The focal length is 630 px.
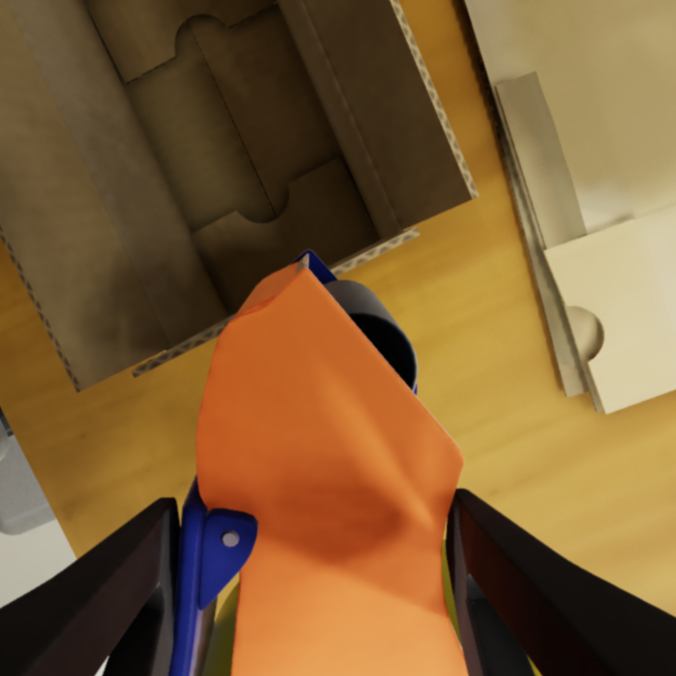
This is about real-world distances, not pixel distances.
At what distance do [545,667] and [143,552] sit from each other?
5.4cm

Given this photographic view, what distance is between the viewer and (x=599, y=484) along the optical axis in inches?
15.14

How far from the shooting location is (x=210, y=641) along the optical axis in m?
0.160

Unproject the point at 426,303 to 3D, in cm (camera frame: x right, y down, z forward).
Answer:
(5.2, -2.0, 37.1)

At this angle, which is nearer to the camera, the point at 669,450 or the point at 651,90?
the point at 651,90

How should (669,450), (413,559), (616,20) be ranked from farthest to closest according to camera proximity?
(669,450), (616,20), (413,559)

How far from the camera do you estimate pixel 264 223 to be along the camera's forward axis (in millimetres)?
355

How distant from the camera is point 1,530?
98.2 cm

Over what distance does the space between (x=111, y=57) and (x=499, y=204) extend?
0.768 feet

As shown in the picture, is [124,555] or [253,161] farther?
[253,161]

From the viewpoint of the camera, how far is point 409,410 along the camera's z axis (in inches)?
3.94

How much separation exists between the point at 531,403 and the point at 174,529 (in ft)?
1.004

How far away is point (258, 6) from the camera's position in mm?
342

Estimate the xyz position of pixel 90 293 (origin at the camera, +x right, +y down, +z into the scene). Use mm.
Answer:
(-85, -15, 214)

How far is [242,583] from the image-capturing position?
0.105 meters

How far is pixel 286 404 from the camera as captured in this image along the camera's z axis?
0.099m

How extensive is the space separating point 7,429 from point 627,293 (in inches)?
32.08

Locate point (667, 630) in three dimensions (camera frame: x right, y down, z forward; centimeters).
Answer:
(3.2, 2.8, 6.2)

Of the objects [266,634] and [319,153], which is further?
[319,153]

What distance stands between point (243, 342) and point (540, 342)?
307 millimetres

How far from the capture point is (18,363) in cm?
37.6

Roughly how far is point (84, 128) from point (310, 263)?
0.512 ft

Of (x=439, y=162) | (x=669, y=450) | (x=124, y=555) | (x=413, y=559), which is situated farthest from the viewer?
(x=669, y=450)
